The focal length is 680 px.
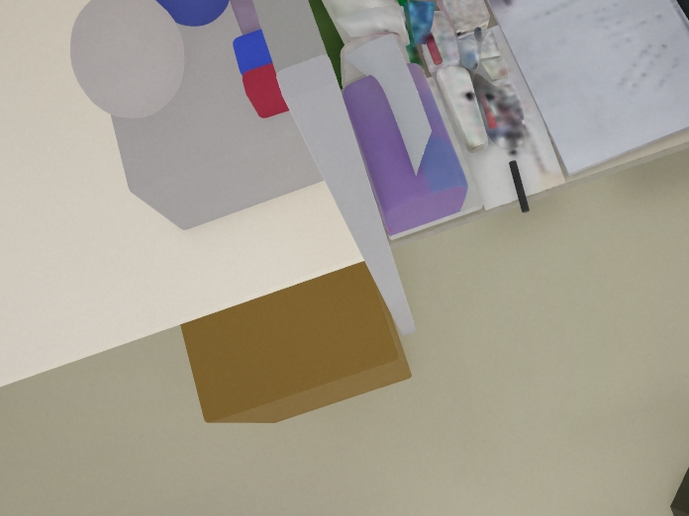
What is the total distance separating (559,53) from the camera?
844 millimetres

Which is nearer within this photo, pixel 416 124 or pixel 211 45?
pixel 416 124

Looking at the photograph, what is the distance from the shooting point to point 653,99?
0.813m

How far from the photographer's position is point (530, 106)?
84.1 cm

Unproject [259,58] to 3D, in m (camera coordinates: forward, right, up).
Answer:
(0.694, -0.087, 0.205)

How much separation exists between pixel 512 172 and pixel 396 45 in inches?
8.98

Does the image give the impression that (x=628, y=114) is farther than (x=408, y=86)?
Yes

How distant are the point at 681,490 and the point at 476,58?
3.251ft

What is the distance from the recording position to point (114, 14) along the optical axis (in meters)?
0.674

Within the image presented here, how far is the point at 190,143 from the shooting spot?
0.730 meters

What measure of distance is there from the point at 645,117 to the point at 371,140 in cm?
34.1

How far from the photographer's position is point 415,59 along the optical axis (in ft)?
2.842

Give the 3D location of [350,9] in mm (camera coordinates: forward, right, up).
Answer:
(804, 8, 295)

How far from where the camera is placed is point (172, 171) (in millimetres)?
725

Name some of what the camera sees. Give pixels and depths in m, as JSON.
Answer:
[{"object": "small blue packet", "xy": [425, 29], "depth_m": 0.867}, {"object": "long white case", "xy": [450, 82], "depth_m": 0.848}]

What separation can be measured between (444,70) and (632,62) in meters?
0.225

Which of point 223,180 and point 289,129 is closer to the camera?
point 289,129

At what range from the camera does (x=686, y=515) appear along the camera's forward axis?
1.266m
